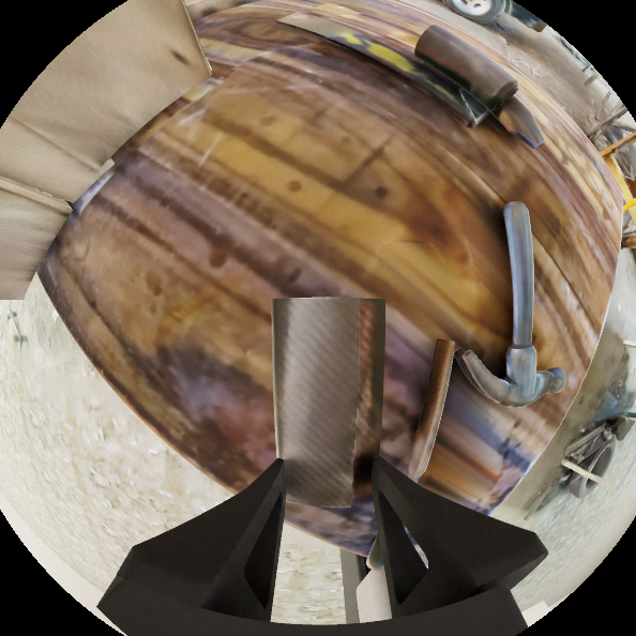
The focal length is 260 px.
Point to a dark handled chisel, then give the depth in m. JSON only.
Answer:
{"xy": [429, 411], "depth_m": 0.172}

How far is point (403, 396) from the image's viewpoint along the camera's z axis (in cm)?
18.4

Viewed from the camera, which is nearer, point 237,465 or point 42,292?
point 237,465

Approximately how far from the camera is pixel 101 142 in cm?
13.6

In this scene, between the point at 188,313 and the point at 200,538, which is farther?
the point at 188,313

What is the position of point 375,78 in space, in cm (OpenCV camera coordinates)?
(5.8, -24.5, 17.7)

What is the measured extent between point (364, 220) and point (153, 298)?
0.592 feet

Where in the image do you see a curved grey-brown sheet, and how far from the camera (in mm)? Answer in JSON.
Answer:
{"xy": [323, 351], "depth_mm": 88}

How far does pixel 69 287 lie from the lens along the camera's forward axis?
183 mm

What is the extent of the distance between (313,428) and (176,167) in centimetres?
23.6

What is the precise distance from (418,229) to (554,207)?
0.626 feet

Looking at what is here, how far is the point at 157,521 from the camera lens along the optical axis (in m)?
0.963

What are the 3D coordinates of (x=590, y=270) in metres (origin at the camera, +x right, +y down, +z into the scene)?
(0.329, -0.058, 0.179)

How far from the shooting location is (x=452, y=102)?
0.171m

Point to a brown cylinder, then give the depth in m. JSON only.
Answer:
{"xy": [457, 65], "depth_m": 0.137}

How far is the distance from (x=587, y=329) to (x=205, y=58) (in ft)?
1.630

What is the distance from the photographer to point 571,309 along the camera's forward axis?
181mm

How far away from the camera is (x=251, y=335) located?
0.601 ft

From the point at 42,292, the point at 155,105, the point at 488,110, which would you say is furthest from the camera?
the point at 42,292

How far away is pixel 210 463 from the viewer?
0.186 m
